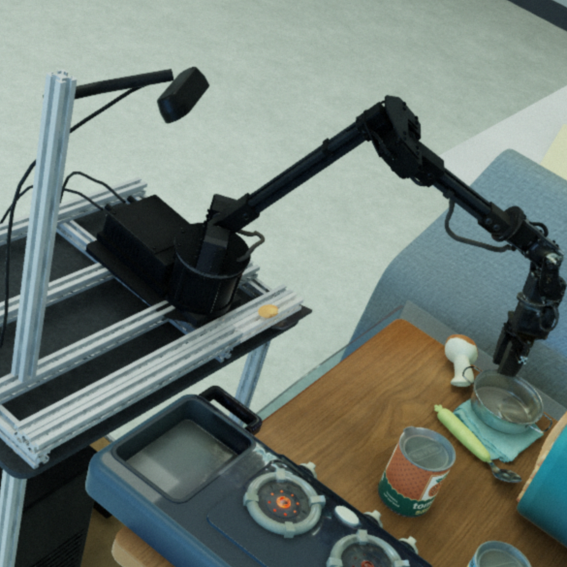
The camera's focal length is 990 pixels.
viewer distance to the silver toy cooking pot at (x=515, y=412) (m) ... 1.31
estimated depth of the spoon at (x=464, y=432) (m) ... 1.24
estimated 3D distance, the tomato can at (x=424, y=466) to the silver toy cooking pot at (x=515, y=412) (m) ... 0.27
